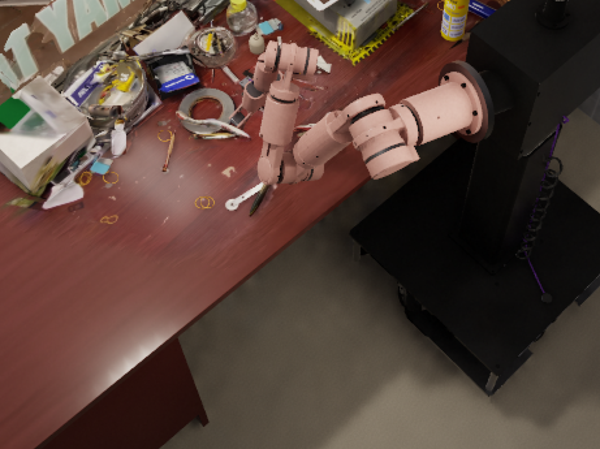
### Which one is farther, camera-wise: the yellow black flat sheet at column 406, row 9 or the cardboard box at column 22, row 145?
The yellow black flat sheet.

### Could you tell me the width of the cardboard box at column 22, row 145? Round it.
0.2 meters.

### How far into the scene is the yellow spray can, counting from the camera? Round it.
2.4 meters.

